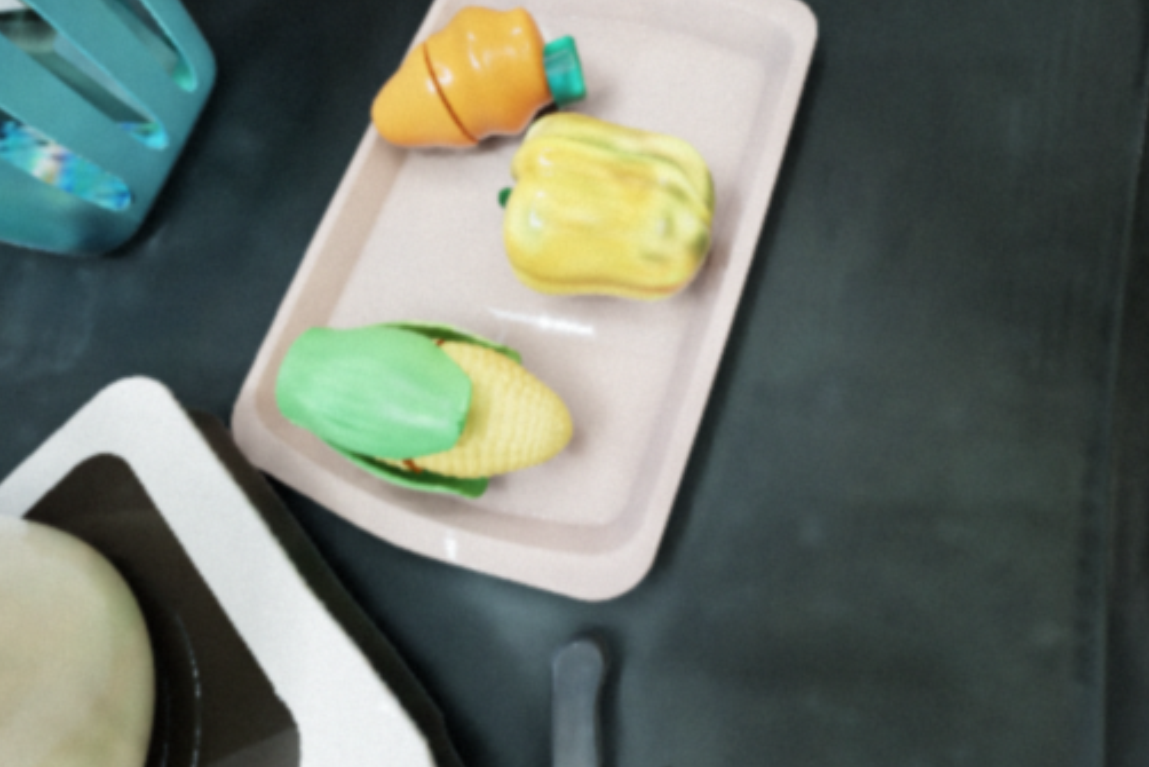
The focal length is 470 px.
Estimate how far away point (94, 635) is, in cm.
10.7
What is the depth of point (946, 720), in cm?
12.5
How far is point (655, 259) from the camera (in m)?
0.124
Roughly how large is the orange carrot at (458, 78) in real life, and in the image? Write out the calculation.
Physical span ≈ 7.4 cm
Edge pixels: (373, 103), (576, 46)
Apparent span = √((576 − 373)² + (103 − 46)²) = 211 px
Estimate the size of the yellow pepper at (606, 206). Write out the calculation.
Physical span ≈ 6.2 cm
Edge pixels: (499, 199), (713, 214)
Apparent span = √((713 − 499)² + (214 − 199)²) = 215 px
